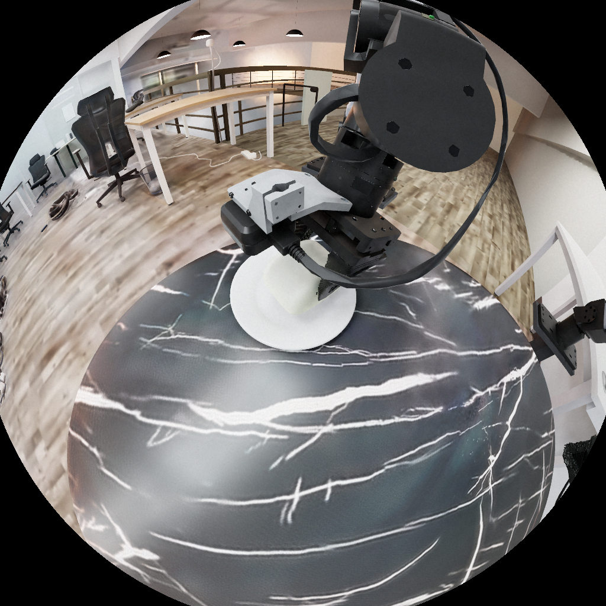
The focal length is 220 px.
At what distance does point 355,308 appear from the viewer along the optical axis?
0.903ft

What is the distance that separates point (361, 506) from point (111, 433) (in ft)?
0.981

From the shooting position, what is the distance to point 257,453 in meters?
0.185

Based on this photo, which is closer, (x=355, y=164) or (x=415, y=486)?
(x=355, y=164)

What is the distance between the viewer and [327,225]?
15.6 centimetres

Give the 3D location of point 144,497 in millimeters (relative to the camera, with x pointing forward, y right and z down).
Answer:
(134, -180, 220)

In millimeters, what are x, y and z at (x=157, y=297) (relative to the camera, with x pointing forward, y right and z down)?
(265, -204, -8)

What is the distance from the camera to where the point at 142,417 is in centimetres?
18.5

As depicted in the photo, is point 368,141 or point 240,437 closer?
point 368,141

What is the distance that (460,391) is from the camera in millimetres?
222

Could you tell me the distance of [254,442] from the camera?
0.190 meters

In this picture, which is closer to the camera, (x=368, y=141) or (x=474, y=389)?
(x=368, y=141)

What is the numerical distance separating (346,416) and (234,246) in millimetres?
275

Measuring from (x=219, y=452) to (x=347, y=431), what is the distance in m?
0.134

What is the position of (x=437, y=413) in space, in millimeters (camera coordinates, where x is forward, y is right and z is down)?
(209, 160, 132)

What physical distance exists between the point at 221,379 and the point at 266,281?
117 millimetres

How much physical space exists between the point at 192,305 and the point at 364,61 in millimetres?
305

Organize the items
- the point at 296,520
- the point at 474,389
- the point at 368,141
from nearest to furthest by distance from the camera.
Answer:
1. the point at 368,141
2. the point at 296,520
3. the point at 474,389

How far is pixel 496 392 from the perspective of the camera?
8.60 inches

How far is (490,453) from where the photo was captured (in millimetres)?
174

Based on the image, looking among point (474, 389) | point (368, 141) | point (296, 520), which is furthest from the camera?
point (474, 389)

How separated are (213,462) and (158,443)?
0.067 m

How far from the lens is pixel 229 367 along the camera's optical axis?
0.748ft
